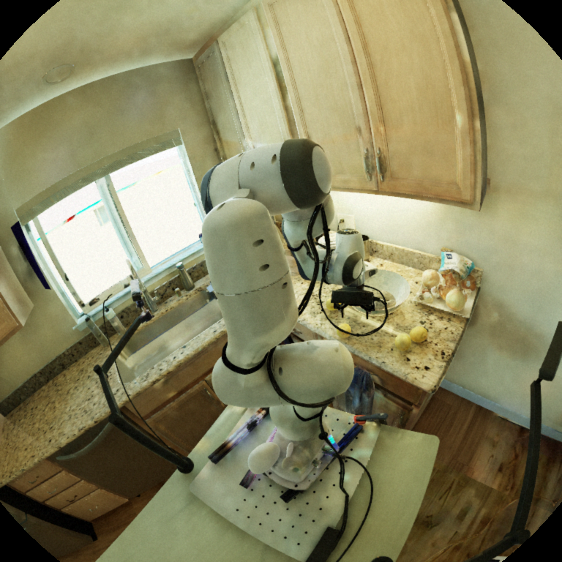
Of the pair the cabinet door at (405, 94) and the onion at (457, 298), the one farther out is the onion.
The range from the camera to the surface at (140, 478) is 103.2 centimetres.
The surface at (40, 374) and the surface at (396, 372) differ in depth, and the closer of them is the surface at (396, 372).
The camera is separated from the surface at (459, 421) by 115.5 centimetres.
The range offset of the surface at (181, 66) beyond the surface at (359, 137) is 33.5 centimetres.
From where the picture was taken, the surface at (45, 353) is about 102.0 centimetres away.
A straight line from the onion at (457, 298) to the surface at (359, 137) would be 73.3 centimetres long.
